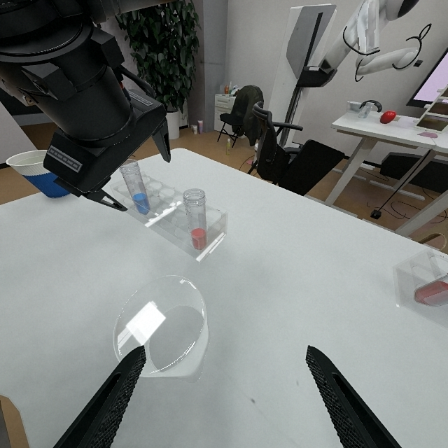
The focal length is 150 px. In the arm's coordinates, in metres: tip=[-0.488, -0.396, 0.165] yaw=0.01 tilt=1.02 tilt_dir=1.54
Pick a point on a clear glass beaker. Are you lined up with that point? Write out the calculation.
Clear glass beaker: at (171, 339)
Going straight down, the gripper lands at: (218, 363)
Offset right in the picture ~ -0.037 m
Offset up in the picture ~ 0.009 m
Picture right, in the arm's axes = (cos(yaw), sin(yaw)) = (cos(0.01), sin(0.01)) = (1.000, 0.010)
Picture up, in the arm's axes = (-sin(yaw), cos(yaw)) = (-0.010, 1.000)
Move = offset right * picture right + offset up * picture up = -0.037 * (1.000, 0.010) + 0.009 * (-0.010, 1.000) = (-0.037, 0.009) m
Target = tip + move = (-0.488, -0.396) + (-0.037, 0.009) = (-0.525, -0.387) m
Length of the move = sqrt((-0.037)**2 + 0.009**2) = 0.038 m
Lined up (within 0.02 m)? 0.038 >= 0.02, so no
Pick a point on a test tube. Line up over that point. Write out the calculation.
Test tube: at (131, 180)
Going straight down, the gripper lands at: (218, 363)
Offset right in the picture ~ -0.155 m
Offset up in the picture ~ 0.224 m
Picture right, in the arm's axes = (cos(yaw), sin(yaw)) = (cos(0.01), sin(0.01)) = (1.000, 0.010)
Picture up, in the arm's axes = (-sin(yaw), cos(yaw)) = (-0.010, 1.000)
Move = offset right * picture right + offset up * picture up = -0.155 * (1.000, 0.010) + 0.224 * (-0.010, 1.000) = (-0.157, 0.222) m
Target = tip + move = (-0.488, -0.396) + (-0.157, 0.222) = (-0.645, -0.174) m
Length of the move = sqrt((-0.157)**2 + 0.222**2) = 0.272 m
Lined up before moving (within 0.02 m)? 0.272 >= 0.02, so no
